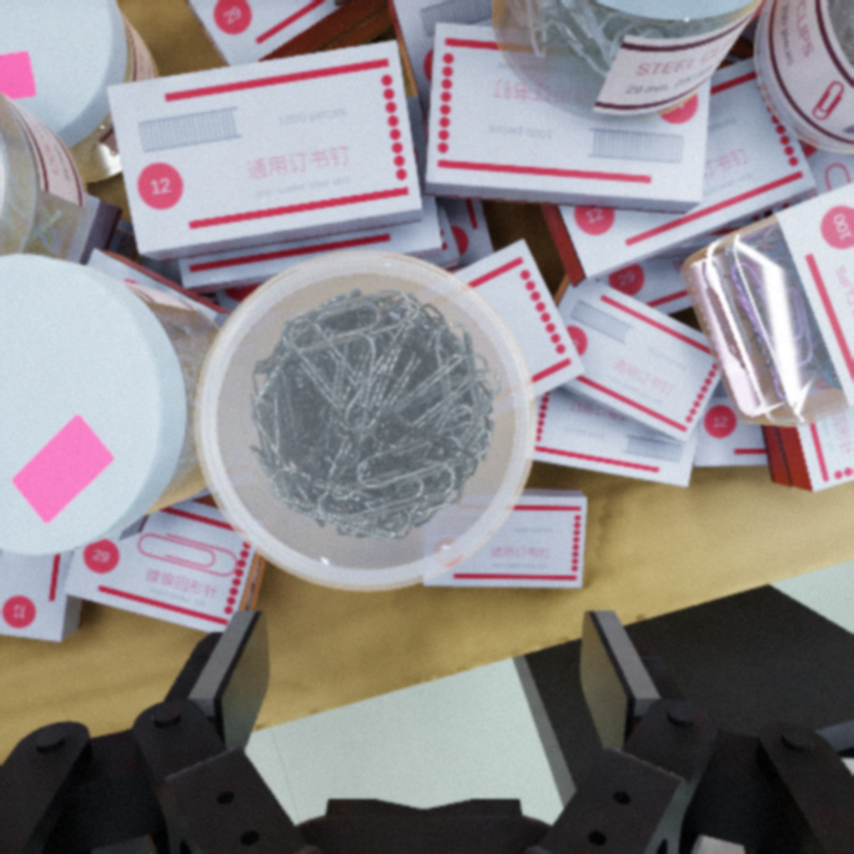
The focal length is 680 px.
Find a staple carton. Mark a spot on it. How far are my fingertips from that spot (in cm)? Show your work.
Where the fingertips would meet: pixel (425, 635), depth ≈ 17.6 cm
Staple carton: pixel (267, 134), depth ≈ 15.8 cm
Ahead = object depth - fingertip depth = 15.8 - 17.6 = -1.8 cm
Right of the fingertips ≈ -3.6 cm
Down from the fingertips ≈ -12.2 cm
Straight-line distance = sqrt(ahead^2 + right^2 + down^2) = sqrt((-1.8)^2 + (-3.6)^2 + (-12.2)^2) = 12.8 cm
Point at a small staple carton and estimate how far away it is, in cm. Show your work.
Location: (631, 336)
Opposite edges: (602, 406), (652, 307)
Size in pixels = sqrt((652 - 602)^2 + (406 - 307)^2) = 111 px
Real size ≈ 3.1 cm
Depth = focal length * real size / size in pixels = 680 * 3.1 / 111 = 19.0 cm
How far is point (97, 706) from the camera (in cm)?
24.0
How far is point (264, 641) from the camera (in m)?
0.168
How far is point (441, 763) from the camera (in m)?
1.206
